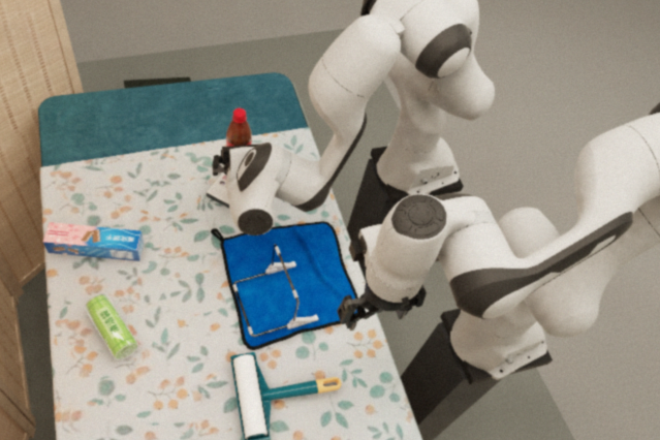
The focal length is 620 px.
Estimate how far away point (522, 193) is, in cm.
262.6
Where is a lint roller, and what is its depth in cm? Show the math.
Position in the image: (248, 401)
Opposite edges: (237, 401), (341, 385)
Size in the image = sqrt((341 - 237)^2 + (401 - 385)^2) = 105 px
Real size: about 22.3 cm
Depth = focal length * real size / size in the image = 620 * 22.3 / 105 = 131.7 cm
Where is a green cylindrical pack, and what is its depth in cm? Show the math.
Position in the image: (121, 335)
Opposite edges: (93, 297), (129, 356)
Size in the image = sqrt((129 - 93)^2 + (356 - 297)^2) = 69 px
Real size: about 14.7 cm
Depth = focal length * real size / size in the image = 620 * 14.7 / 69 = 132.1 cm
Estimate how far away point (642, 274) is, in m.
2.470
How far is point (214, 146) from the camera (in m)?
1.648
